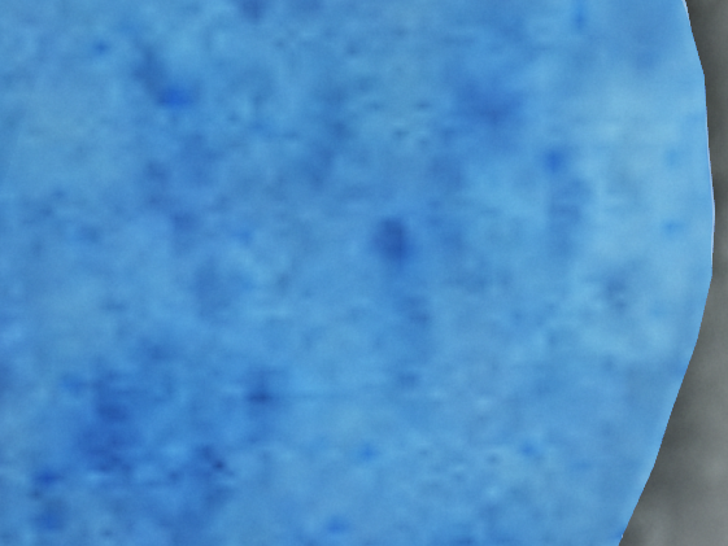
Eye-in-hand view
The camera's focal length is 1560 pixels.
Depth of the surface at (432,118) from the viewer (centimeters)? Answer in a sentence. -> Its depth is about 13 cm.
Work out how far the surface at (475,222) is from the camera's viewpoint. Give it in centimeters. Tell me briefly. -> Maybe 14 cm.
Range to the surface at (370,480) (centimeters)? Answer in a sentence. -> That's 14 cm.
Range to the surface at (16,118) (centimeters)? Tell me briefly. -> Depth: 13 cm.
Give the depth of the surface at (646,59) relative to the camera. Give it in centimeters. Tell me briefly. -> About 13 cm.
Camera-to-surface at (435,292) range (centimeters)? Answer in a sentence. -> The surface at (435,292) sits about 14 cm away.
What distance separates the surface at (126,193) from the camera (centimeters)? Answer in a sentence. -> That's 13 cm.
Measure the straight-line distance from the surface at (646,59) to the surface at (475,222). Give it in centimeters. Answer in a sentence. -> The distance is about 2 cm.
